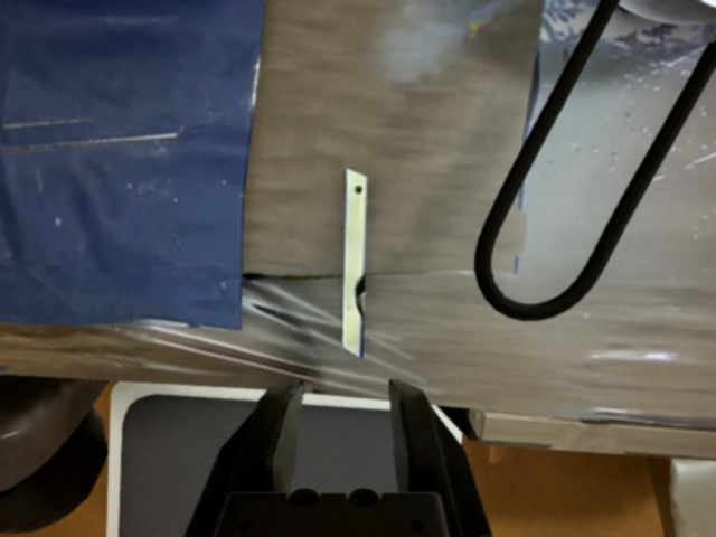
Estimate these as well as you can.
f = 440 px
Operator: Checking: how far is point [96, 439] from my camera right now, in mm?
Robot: It's 326 mm away.
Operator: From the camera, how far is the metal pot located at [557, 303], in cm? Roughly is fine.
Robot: The depth is 12 cm.
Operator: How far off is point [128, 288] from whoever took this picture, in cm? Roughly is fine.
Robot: I'd say 20 cm.
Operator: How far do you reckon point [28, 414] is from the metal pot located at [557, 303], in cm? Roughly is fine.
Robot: Approximately 31 cm.
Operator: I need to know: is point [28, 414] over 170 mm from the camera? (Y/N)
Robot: Y
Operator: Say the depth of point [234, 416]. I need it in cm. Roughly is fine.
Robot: Close to 50 cm.
